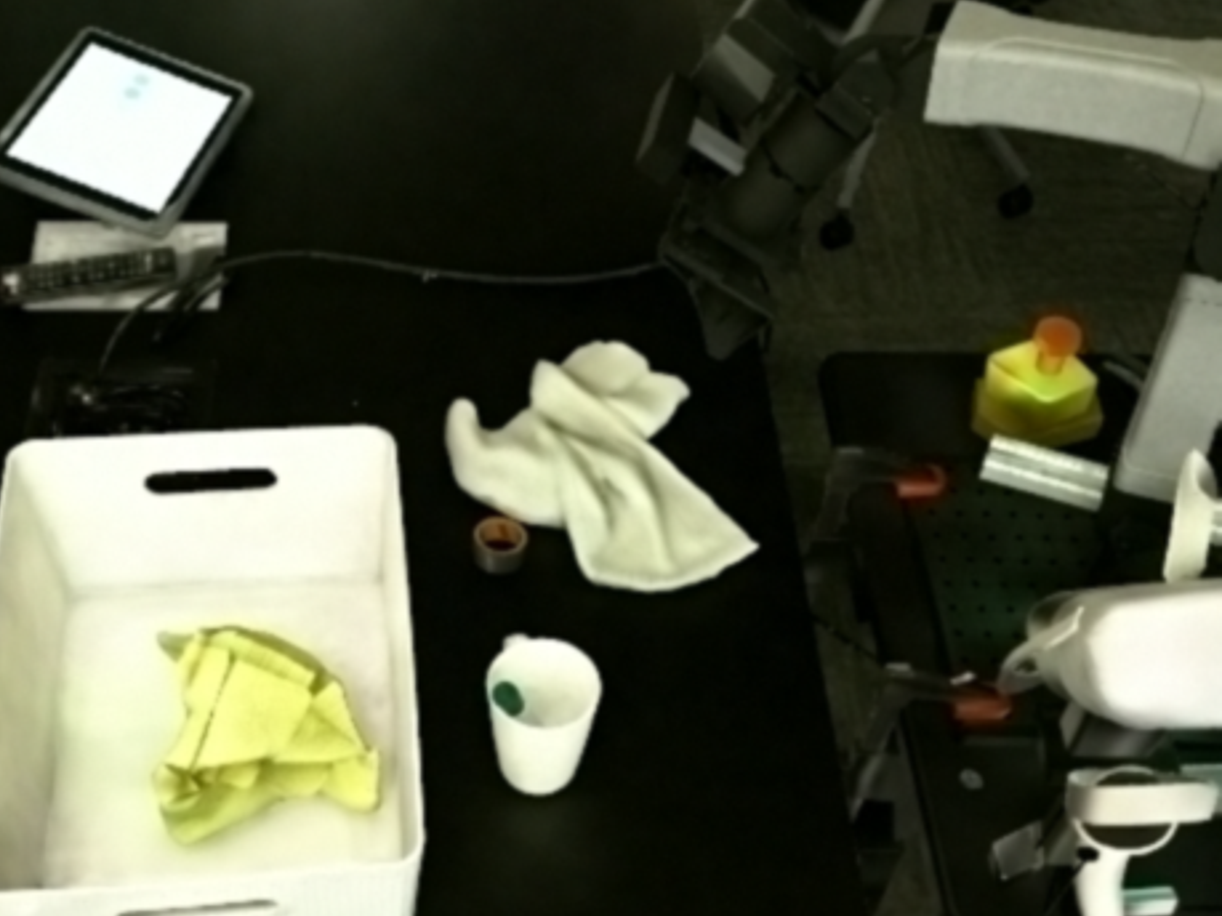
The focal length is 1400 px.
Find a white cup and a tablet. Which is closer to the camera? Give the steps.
White cup: pixel (541, 677), depth: about 106.0 cm
Tablet: pixel (129, 171), depth: about 143.6 cm
Depths: 106.0 < 143.6
Answer: white cup
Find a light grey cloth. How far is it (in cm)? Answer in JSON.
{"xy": [632, 501], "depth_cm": 122.4}
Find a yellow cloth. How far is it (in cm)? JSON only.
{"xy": [246, 696], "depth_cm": 94.9}
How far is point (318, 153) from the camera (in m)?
1.552
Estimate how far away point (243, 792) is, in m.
1.014
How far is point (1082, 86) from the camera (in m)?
0.850
